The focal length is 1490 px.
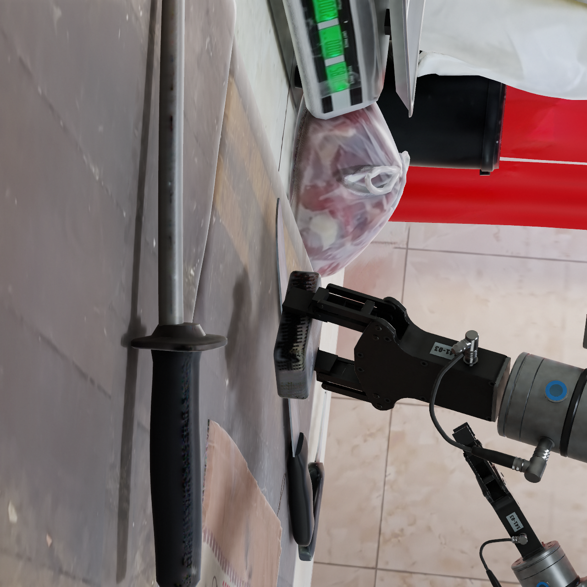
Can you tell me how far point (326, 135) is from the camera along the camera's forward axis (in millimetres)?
1432

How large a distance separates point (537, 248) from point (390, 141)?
4.977ft

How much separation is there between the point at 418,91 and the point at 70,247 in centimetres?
129.5

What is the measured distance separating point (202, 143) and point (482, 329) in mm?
2090

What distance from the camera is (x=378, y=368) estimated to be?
97.7 centimetres

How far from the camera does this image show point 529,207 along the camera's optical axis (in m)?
2.60

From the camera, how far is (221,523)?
0.99 m

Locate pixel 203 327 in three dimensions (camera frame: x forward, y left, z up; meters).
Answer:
(0.901, 0.055, -0.021)

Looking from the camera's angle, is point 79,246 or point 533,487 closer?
point 79,246

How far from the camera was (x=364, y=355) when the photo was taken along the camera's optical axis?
0.97 m

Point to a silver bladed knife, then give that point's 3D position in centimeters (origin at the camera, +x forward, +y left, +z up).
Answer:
(298, 517), at (135.0, -0.4, -20.3)

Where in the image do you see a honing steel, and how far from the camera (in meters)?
(170, 505), 0.723 meters

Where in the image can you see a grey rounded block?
(296, 376)

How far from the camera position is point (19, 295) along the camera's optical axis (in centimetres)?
56.2

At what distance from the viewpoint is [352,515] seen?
281.8cm

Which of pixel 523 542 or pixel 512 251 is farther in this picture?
pixel 512 251

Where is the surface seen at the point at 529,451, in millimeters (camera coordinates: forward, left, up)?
(2818, -447, -299)

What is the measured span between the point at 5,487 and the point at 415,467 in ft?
7.58

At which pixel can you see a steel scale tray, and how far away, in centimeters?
[404,37], 125.7 centimeters

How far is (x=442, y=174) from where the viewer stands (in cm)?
249.6

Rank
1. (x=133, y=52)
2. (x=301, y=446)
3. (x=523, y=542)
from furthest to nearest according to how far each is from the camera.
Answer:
(x=523, y=542), (x=301, y=446), (x=133, y=52)
